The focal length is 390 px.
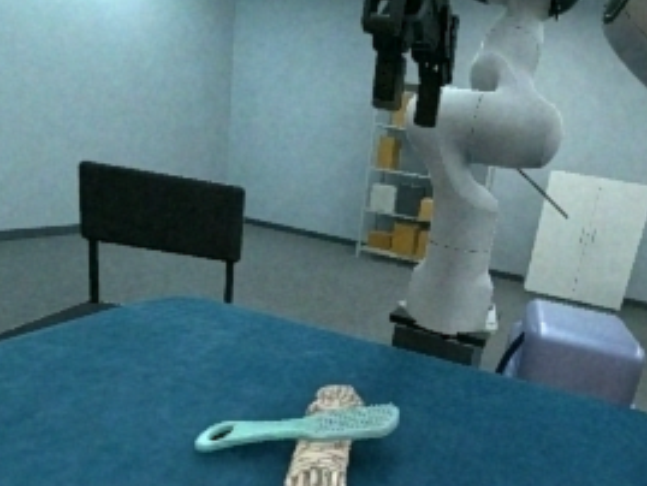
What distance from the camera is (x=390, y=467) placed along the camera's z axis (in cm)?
33.0

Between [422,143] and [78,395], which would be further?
[422,143]

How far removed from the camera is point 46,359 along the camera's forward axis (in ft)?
1.675

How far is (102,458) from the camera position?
0.359 m

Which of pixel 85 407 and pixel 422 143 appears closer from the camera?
pixel 85 407

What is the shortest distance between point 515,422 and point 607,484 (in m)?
0.107

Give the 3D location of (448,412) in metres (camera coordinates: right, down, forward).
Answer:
(0.150, 0.192, 0.406)

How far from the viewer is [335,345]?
0.564 meters

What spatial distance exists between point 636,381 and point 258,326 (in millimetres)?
626

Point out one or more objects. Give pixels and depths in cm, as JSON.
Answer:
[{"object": "mint green brush", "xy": [359, 424], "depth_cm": 31.6}]

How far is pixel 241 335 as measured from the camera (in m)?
0.584

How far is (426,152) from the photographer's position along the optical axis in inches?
24.20

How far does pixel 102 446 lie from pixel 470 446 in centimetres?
31.5

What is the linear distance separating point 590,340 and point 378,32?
23.61 inches

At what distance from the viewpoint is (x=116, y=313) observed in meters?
0.638

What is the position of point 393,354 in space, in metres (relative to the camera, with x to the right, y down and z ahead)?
(0.114, 0.161, 0.539)

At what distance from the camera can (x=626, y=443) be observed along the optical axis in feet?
1.123
